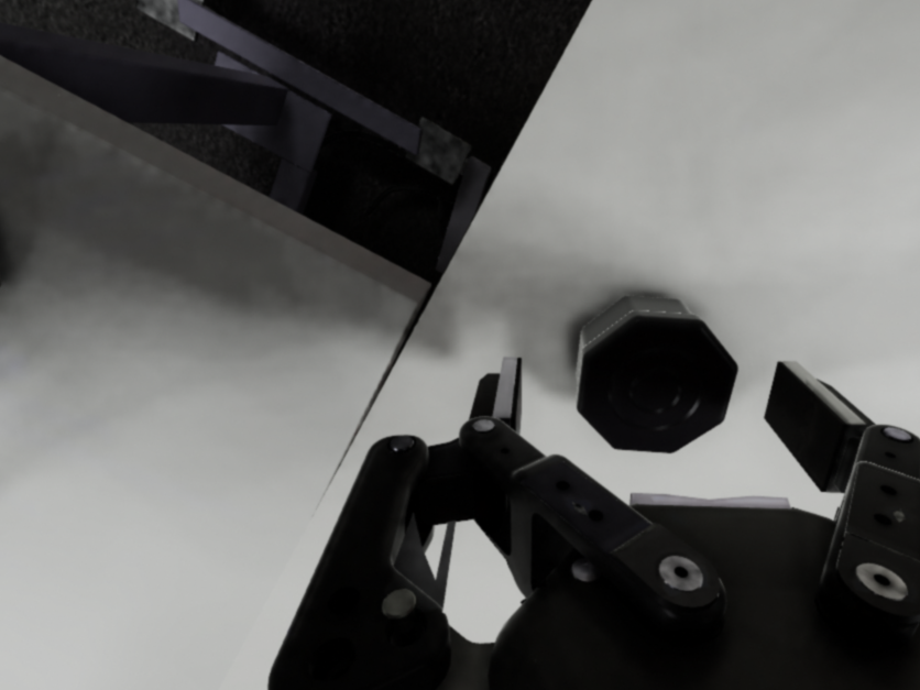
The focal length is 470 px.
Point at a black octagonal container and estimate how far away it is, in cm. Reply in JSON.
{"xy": [641, 351], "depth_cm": 15.2}
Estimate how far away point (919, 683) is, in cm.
6.3
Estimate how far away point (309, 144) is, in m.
0.76
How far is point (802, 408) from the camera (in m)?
0.14
